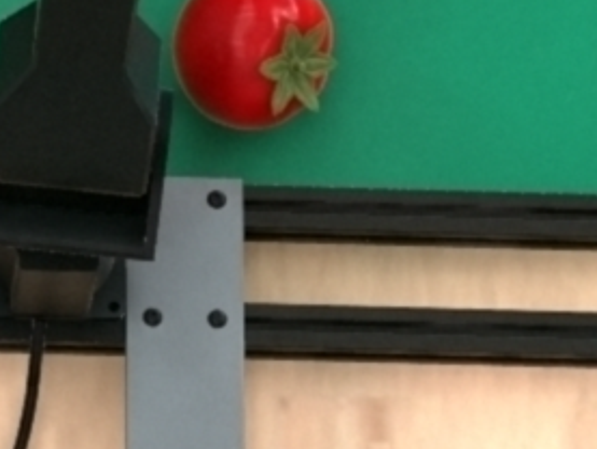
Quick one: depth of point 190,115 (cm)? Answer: 241 centimeters
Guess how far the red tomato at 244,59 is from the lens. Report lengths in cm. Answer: 235 centimeters
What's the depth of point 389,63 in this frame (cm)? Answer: 243 centimeters
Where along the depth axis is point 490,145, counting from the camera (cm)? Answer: 242 centimeters
